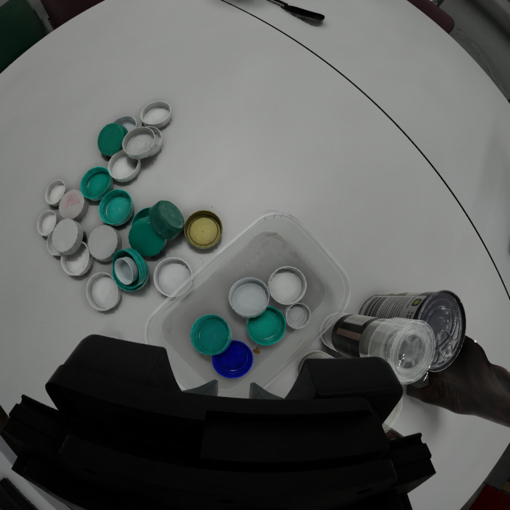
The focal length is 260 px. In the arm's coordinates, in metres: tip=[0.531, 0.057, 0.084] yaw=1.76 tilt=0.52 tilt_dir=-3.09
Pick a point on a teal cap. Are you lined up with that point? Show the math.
Teal cap: pixel (203, 337)
Where the gripper would land: (228, 348)
Offset right in the picture ≈ -0.026 m
Offset up in the picture ≈ 0.009 m
Picture right, in the arm's axes = (cos(yaw), sin(yaw)) = (cos(1.76), sin(1.76)) = (-0.188, 0.982)
Picture up, in the arm's axes = (-sin(yaw), cos(yaw)) = (-0.982, -0.188)
Move = offset right * picture right + offset up * picture up = -0.026 * (-0.188, 0.982) + 0.009 * (-0.982, -0.188) = (-0.004, -0.027) m
New position = tip + move = (0.531, 0.057) + (-0.004, -0.027) = (0.527, 0.030) m
Length of the move = sqrt((-0.004)^2 + (-0.027)^2) = 0.027 m
Lined up (within 0.02 m)? 0.027 >= 0.02, so no
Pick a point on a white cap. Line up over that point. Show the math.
White cap: pixel (97, 291)
Where the gripper would land: (228, 348)
Offset right in the picture ≈ -0.151 m
Offset up in the picture ≈ 0.043 m
Picture right, in the arm's axes = (cos(yaw), sin(yaw)) = (cos(1.76), sin(1.76)) = (-0.188, 0.982)
Picture up, in the arm's axes = (-sin(yaw), cos(yaw)) = (-0.982, -0.188)
Move = offset right * picture right + offset up * picture up = -0.151 * (-0.188, 0.982) + 0.043 * (-0.982, -0.188) = (-0.014, -0.156) m
New position = tip + move = (0.531, 0.057) + (-0.014, -0.156) = (0.517, -0.099) m
Length of the move = sqrt((-0.014)^2 + (-0.156)^2) = 0.157 m
Lined up before the move (within 0.02 m)? 0.157 >= 0.02, so no
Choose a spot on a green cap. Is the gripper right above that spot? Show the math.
Green cap: pixel (273, 331)
Where the gripper would land: (228, 348)
Offset right in the picture ≈ 0.047 m
Offset up in the picture ≈ 0.021 m
Picture right, in the arm's axes = (cos(yaw), sin(yaw)) = (cos(1.76), sin(1.76)) = (-0.188, 0.982)
Picture up, in the arm's axes = (-sin(yaw), cos(yaw)) = (-0.982, -0.188)
Move = offset right * picture right + offset up * picture up = 0.047 * (-0.188, 0.982) + 0.021 * (-0.982, -0.188) = (-0.029, 0.042) m
New position = tip + move = (0.531, 0.057) + (-0.029, 0.042) = (0.502, 0.099) m
Length of the move = sqrt((-0.029)^2 + 0.042^2) = 0.051 m
Lined up (within 0.02 m)? 0.051 >= 0.02, so no
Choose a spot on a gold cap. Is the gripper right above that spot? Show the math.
Gold cap: pixel (205, 223)
Where the gripper would land: (228, 348)
Offset right in the picture ≈ -0.035 m
Offset up in the picture ≈ 0.129 m
Picture right, in the arm's axes = (cos(yaw), sin(yaw)) = (cos(1.76), sin(1.76)) = (-0.188, 0.982)
Picture up, in the arm's axes = (-sin(yaw), cos(yaw)) = (-0.982, -0.188)
Move = offset right * picture right + offset up * picture up = -0.035 * (-0.188, 0.982) + 0.129 * (-0.982, -0.188) = (-0.120, -0.059) m
New position = tip + move = (0.531, 0.057) + (-0.120, -0.059) = (0.411, -0.002) m
Length of the move = sqrt((-0.120)^2 + (-0.059)^2) = 0.134 m
Lined up (within 0.02 m)? 0.134 >= 0.02, so no
